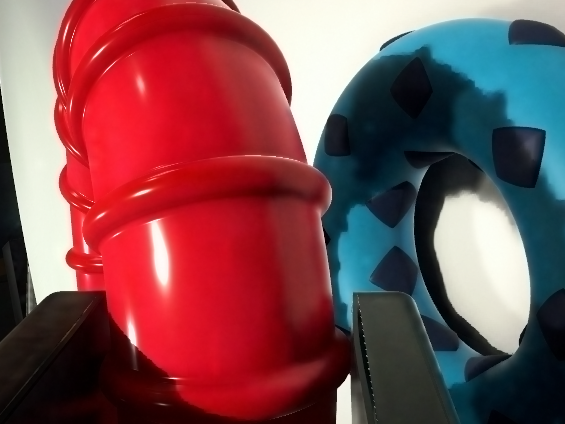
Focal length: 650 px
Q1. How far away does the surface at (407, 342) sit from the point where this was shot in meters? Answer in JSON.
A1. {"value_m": 0.059}

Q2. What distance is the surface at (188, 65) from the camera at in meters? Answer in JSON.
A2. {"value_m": 0.067}

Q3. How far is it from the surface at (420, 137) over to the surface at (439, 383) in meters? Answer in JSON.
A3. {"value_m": 0.080}

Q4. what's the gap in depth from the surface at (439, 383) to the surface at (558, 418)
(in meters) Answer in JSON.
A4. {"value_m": 0.049}

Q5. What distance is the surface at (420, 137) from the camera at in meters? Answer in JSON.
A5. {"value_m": 0.126}

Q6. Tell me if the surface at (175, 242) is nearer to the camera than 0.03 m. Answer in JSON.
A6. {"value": false}

